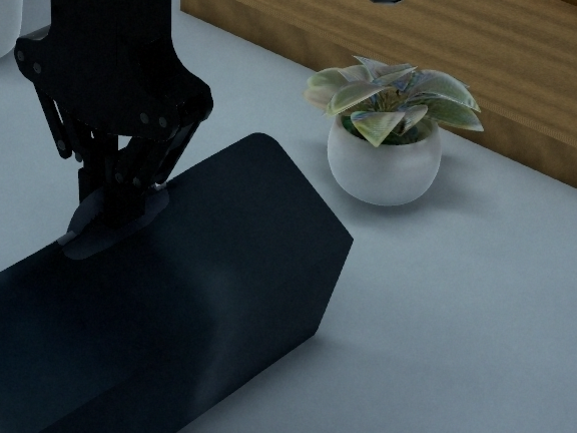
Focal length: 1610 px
camera distance: pixel 153,85 less than the small potted plant located at 387,147?
A. No
B. Yes

B. Yes

camera distance: pixel 324,52 less than pixel 1,306?
A. No
B. Yes

A. No

camera distance: pixel 237,260 less than pixel 393,204?
A. No
B. Yes

B. Yes

camera distance: pixel 94,392 less than pixel 330,145?
A. No
B. Yes

B. Yes

Please compute the straight-line distance between the small potted plant located at 387,147 and pixel 324,52.
A. 78mm
B. 346mm
C. 165mm
D. 37mm

C. 165mm

